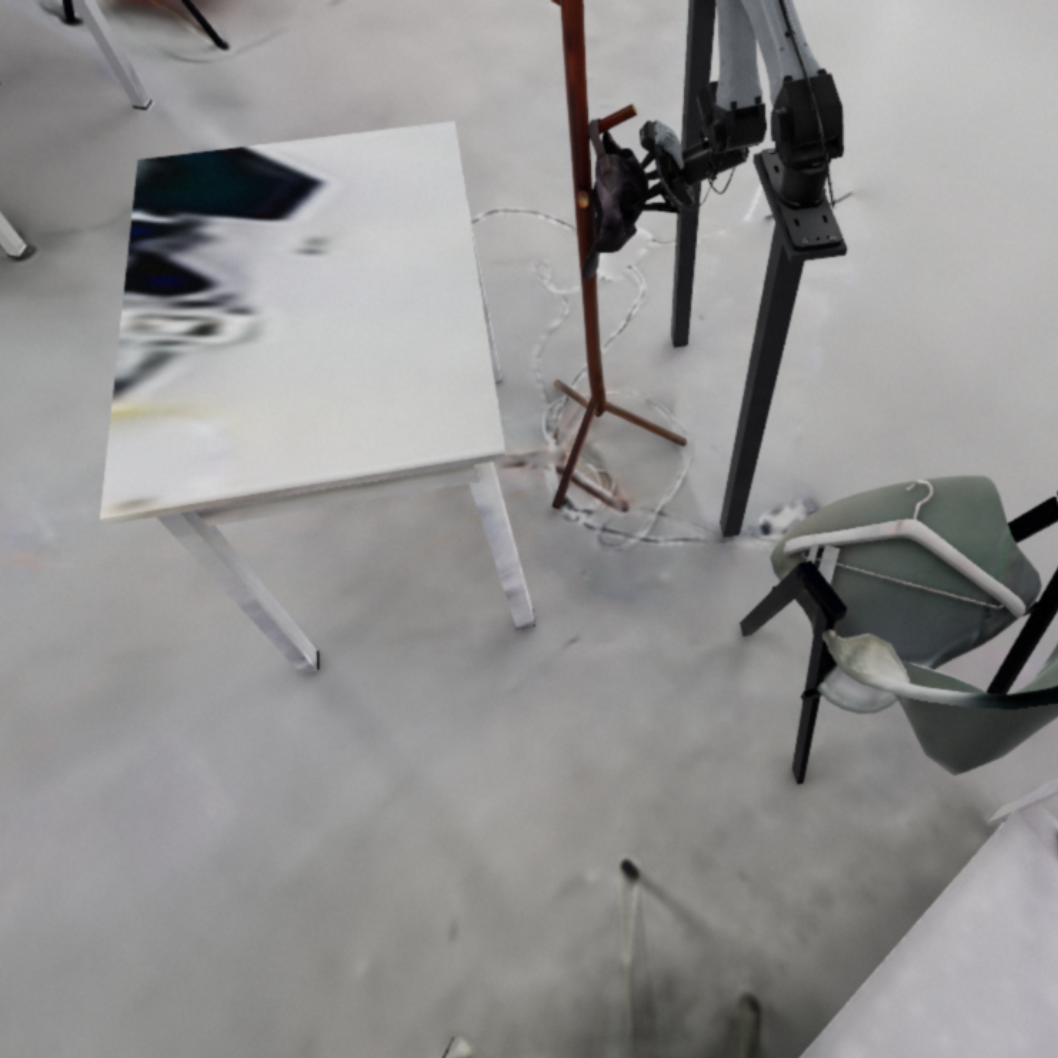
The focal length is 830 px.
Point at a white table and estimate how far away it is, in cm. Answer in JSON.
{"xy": [326, 276], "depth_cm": 145.6}
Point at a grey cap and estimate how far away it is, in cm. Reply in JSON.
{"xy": [630, 186], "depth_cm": 141.8}
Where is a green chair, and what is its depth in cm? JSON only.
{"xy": [865, 653], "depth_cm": 124.5}
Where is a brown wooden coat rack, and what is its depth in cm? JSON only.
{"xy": [600, 400], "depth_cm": 198.8}
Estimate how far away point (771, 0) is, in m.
1.074
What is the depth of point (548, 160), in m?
2.690
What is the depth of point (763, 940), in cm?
165.6
